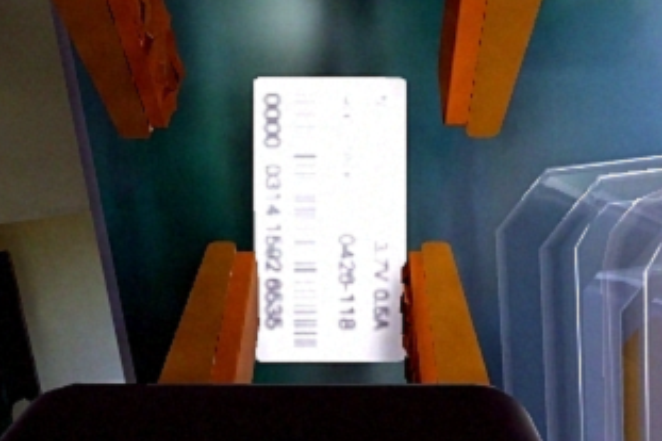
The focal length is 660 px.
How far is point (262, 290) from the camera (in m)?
0.105
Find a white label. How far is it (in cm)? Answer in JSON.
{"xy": [337, 162], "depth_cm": 10.4}
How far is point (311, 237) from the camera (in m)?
0.105
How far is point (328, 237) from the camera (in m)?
0.105
